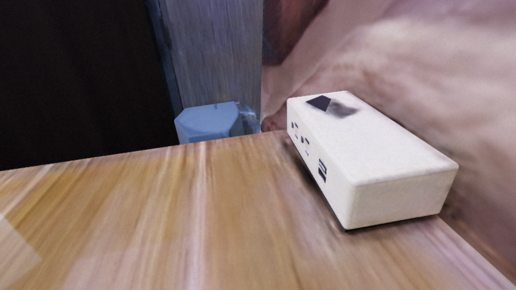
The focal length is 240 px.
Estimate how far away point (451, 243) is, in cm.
15.4
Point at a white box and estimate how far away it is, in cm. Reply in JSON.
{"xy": [354, 168], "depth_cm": 15.1}
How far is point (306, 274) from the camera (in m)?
0.144
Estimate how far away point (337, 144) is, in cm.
17.6
